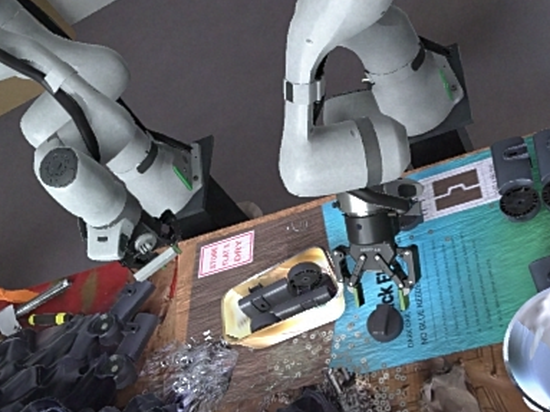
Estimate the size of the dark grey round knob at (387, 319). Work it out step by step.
Real size ≈ 6.1 cm
Edge pixels: (371, 335), (397, 310)
Size in pixels = √((397 - 371)² + (335 - 310)²) = 36 px
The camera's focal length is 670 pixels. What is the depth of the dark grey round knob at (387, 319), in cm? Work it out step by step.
Depth = focal length · real size / size in pixels = 670 · 6.1 / 36 = 113.5 cm
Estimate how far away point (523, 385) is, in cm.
79.7
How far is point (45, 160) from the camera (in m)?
1.054
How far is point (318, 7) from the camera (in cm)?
80.9
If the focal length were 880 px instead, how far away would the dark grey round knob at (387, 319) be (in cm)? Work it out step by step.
Depth = focal length · real size / size in pixels = 880 · 6.1 / 36 = 149.1 cm
